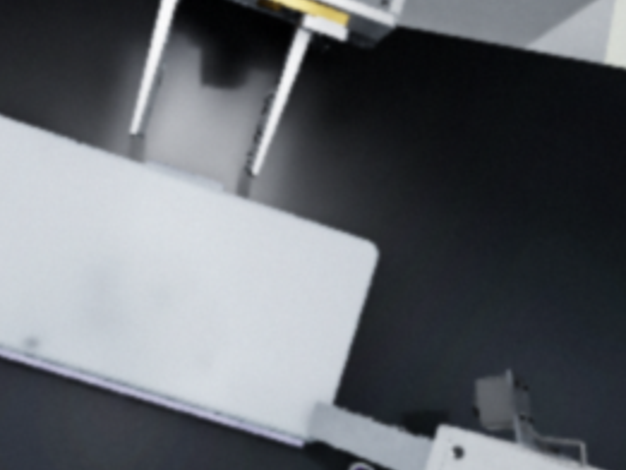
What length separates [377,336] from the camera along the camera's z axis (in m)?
0.444

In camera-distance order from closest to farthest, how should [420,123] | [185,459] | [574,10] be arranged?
[185,459], [420,123], [574,10]

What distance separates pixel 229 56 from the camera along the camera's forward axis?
440 millimetres

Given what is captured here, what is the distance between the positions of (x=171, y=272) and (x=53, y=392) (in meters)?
0.106

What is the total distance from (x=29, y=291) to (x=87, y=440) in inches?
3.97

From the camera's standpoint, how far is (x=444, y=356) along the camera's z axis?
1.487 ft

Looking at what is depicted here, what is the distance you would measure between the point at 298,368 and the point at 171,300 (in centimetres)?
8.2

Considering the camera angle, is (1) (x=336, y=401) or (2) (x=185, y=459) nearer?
(2) (x=185, y=459)

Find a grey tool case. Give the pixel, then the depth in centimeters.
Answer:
(56, 281), 36.3 centimeters

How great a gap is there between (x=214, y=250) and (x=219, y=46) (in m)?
0.136

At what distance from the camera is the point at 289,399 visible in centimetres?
38.8

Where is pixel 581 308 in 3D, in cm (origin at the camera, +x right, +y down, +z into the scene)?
(17.4, 5.0, 48.0)

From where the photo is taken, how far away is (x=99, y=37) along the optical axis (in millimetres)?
421

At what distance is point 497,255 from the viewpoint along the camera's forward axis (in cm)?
46.9

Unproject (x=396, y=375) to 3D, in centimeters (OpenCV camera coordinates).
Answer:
(5.2, 9.0, 44.4)

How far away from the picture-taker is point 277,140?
44.2cm

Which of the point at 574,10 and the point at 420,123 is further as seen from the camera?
the point at 574,10

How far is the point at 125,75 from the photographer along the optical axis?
1.387 ft
